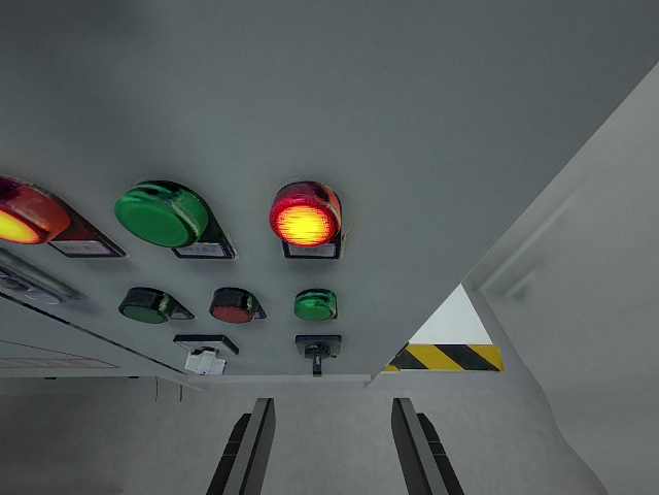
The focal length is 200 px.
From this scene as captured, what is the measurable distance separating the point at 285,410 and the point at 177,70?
1.404 meters

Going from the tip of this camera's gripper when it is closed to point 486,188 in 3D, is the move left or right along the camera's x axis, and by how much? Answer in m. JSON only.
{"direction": "right", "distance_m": 0.067}

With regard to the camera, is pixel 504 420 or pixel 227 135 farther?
pixel 504 420

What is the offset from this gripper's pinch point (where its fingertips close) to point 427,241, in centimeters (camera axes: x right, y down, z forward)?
(5.3, -8.4, 1.6)

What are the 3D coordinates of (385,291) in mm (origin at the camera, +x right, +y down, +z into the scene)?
(42, 33, 150)

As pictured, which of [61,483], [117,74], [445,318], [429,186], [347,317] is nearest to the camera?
[117,74]

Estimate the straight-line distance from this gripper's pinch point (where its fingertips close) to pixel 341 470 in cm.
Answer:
128.6

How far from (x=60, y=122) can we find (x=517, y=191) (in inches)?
6.97

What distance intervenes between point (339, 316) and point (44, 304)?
238mm

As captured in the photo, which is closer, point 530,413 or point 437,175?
point 437,175

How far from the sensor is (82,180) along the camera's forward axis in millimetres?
83

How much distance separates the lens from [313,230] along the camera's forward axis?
86 millimetres

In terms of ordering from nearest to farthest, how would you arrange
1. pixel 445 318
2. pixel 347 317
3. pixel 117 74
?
pixel 117 74 → pixel 347 317 → pixel 445 318

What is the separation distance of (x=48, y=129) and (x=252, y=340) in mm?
214

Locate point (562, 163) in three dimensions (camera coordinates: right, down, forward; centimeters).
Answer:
(9.3, -3.4, 8.0)

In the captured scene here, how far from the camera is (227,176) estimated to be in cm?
8.2

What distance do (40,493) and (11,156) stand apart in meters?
1.792

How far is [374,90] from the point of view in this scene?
62mm

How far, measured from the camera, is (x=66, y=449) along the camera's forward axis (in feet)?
3.185

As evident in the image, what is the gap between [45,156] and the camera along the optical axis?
0.248 ft

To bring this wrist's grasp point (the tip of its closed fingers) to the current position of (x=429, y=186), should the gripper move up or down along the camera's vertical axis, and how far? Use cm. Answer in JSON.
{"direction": "up", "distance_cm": 10.7}

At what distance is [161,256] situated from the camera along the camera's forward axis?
0.118 metres

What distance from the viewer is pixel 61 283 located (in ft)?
0.444

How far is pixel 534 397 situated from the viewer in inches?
45.05

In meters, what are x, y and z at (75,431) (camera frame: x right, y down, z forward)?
(-1.290, 0.934, 1.014)

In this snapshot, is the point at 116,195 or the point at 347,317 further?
the point at 347,317

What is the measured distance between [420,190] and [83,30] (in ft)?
0.378
